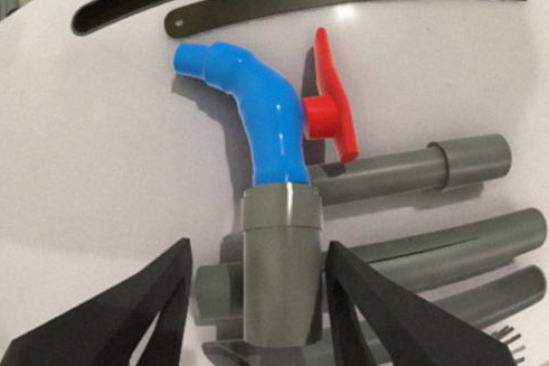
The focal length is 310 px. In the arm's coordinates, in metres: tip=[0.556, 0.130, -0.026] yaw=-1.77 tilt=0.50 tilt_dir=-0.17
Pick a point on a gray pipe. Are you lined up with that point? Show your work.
Gray pipe: pixel (427, 250)
Spot straight below the gripper: (259, 251)
Error right in the picture ≈ 0.084 m
Error up in the picture ≈ -0.005 m
Picture right, in the arm's axes = (cos(yaw), sin(yaw)) = (cos(-1.77), sin(-1.77)) = (-0.198, -0.980)
Picture up, in the arm's axes = (-sin(yaw), cos(yaw)) = (0.980, -0.198)
Move = error right × picture right + error up × picture up = 0.084 × (-0.198, -0.980) + (-0.005) × (0.980, -0.198) = (-0.022, -0.081) m
Goal = tip + move = (0.556, 0.130) + (-0.022, -0.081) = (0.534, 0.049) m
Distance to move = √((-0.022)² + (-0.081)²) = 0.084 m
Lined up (within 0.02 m)? 0.084 ≥ 0.02, so no
